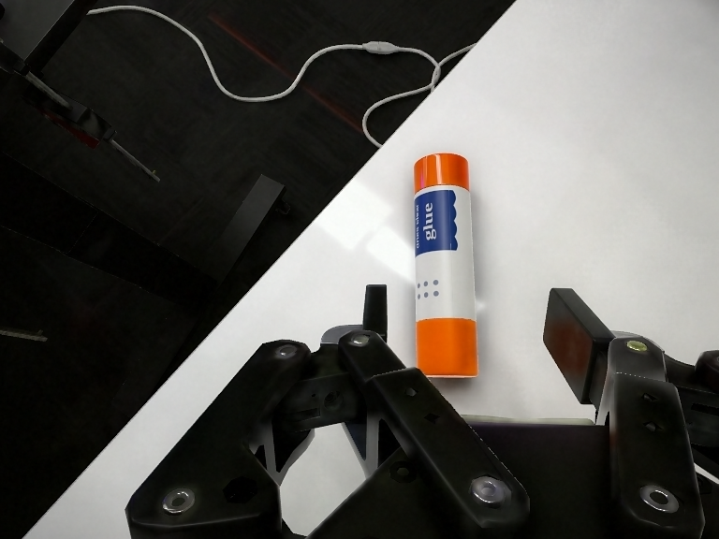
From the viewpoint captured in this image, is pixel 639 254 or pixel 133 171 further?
pixel 133 171

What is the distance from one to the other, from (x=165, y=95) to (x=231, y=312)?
125.1 cm

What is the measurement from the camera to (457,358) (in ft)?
0.658

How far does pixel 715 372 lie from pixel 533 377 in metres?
0.115

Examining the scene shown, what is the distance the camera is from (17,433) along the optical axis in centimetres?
109.0

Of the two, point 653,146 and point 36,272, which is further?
point 36,272

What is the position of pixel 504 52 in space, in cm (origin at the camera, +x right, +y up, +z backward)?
(8.1, 12.1, -26.7)

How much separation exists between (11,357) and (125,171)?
20.71 inches

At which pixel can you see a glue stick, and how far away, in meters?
[442, 199], 0.219 meters

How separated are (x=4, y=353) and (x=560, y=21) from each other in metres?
1.342

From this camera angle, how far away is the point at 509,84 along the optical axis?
0.262m

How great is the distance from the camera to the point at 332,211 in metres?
0.250

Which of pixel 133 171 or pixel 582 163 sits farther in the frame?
pixel 133 171

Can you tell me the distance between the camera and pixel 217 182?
1.218 metres

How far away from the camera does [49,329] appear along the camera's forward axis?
1.148m

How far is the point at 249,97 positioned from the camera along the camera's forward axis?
1.274 m

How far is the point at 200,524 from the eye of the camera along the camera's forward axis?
0.072 metres

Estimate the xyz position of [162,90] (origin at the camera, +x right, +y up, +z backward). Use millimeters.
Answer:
(-536, 488, -1298)
